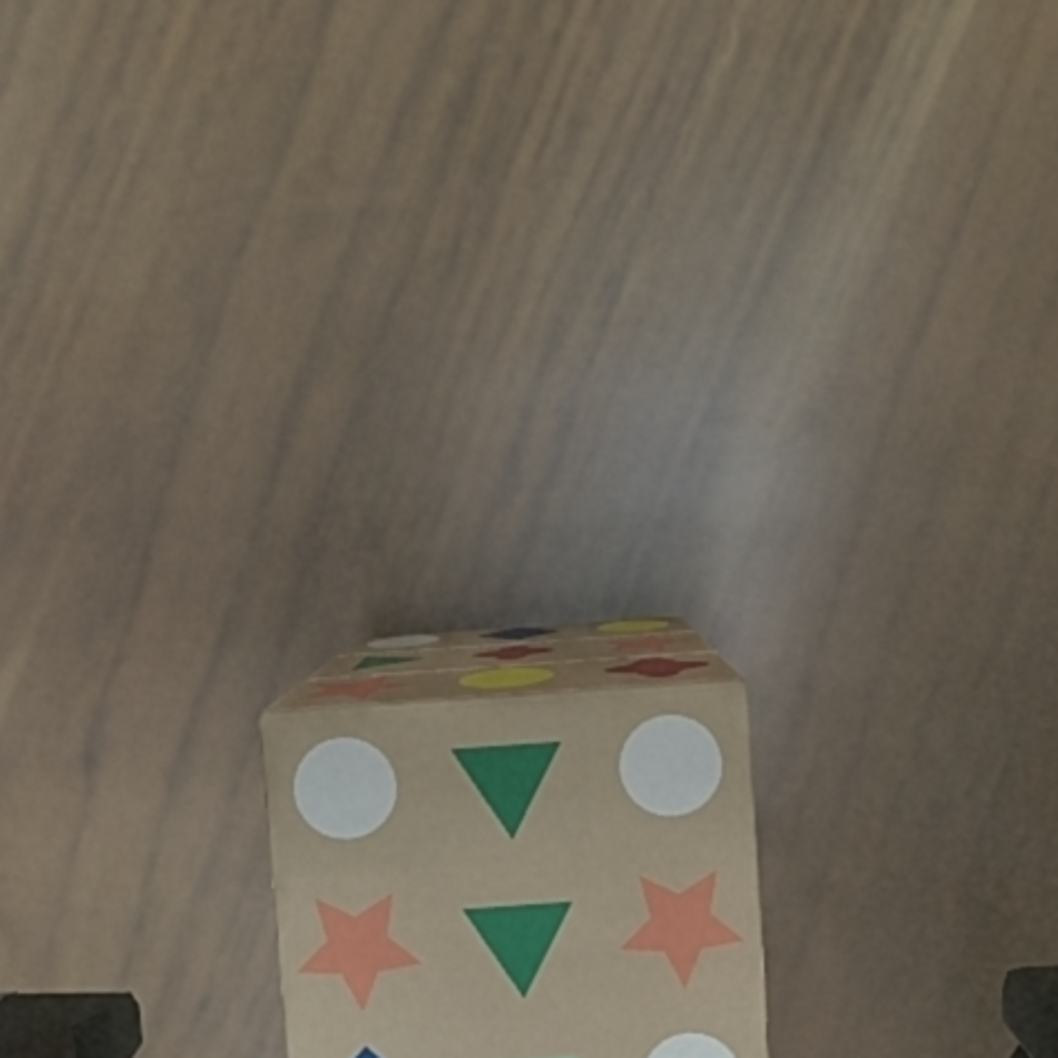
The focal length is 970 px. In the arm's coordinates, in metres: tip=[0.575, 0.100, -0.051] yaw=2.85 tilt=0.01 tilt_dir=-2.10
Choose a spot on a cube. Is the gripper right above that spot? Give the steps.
Cube: at (444, 934)
Going straight down, the gripper lands at: (569, 923)
Offset right in the image ≈ -0.015 m
Offset up in the image ≈ 0.000 m
Image right, in the arm's axes = (cos(yaw), sin(yaw)) = (cos(2.85), sin(2.85)) = (-0.958, 0.287)
Image up, in the arm's axes = (-sin(yaw), cos(yaw)) = (-0.287, -0.958)
Move = offset right × image right + offset up × image up = -0.015 × (-0.958, 0.287) + 0.000 × (-0.287, -0.958) = (0.014, -0.004) m
New position = tip + move = (0.575, 0.100) + (0.014, -0.004) = (0.589, 0.096) m
Length of the move = √(0.014² + (-0.004)²) = 0.015 m
Lined up (within 0.02 m)? 0.015 < 0.02, so yes
